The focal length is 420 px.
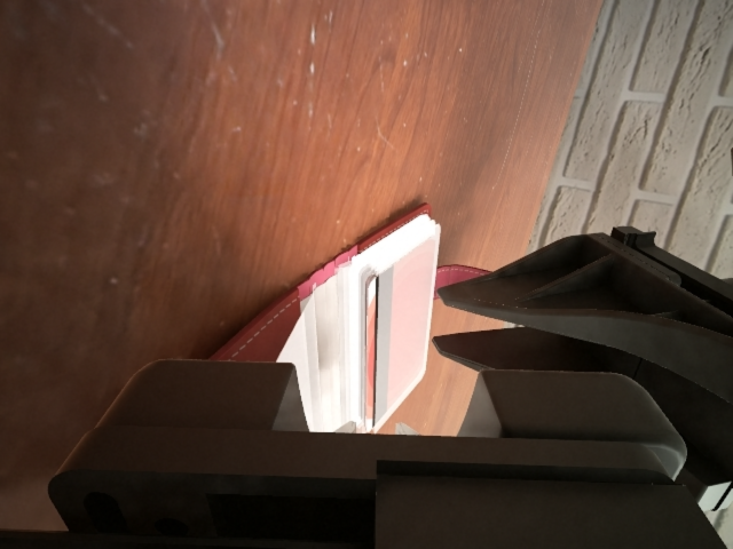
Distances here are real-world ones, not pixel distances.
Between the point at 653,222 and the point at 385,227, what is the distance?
497mm

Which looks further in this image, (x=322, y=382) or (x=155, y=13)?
(x=322, y=382)

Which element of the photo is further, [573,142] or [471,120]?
[573,142]

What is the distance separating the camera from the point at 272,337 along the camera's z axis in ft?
0.428

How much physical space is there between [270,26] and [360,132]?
0.051m

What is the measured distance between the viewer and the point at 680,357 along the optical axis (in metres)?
0.150

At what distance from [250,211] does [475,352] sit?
0.141 m

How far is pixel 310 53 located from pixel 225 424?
0.106 m

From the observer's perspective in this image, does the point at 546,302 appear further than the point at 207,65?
Yes

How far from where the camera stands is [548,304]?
188 millimetres

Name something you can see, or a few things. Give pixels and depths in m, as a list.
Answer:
- card (370, 404): 0.195 m

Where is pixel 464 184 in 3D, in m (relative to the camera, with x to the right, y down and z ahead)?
(0.060, -0.055, 0.262)

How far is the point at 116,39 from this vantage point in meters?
0.075

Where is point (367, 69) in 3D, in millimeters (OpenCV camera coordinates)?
(0, -69, 142)

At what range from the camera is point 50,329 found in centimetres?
8.0

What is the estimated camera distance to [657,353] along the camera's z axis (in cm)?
15.6

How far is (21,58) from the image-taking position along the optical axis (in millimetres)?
65

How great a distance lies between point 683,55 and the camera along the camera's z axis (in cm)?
51.7
